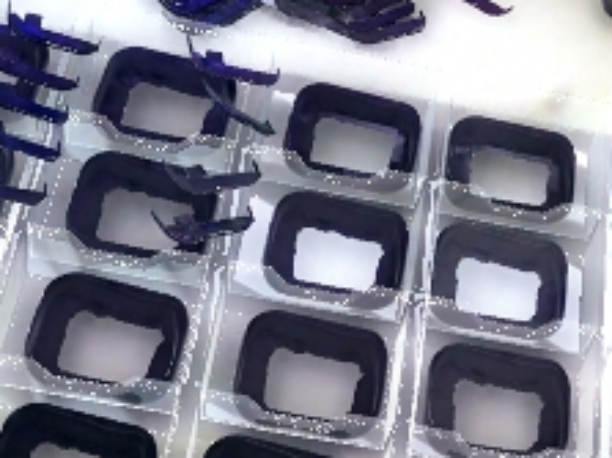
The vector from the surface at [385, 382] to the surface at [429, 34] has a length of 0.200 metres.
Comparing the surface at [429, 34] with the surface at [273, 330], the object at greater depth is the surface at [429, 34].
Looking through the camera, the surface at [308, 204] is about 0.714 metres away.
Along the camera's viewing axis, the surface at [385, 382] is 0.662 metres out.
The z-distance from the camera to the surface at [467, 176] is 0.740 metres.
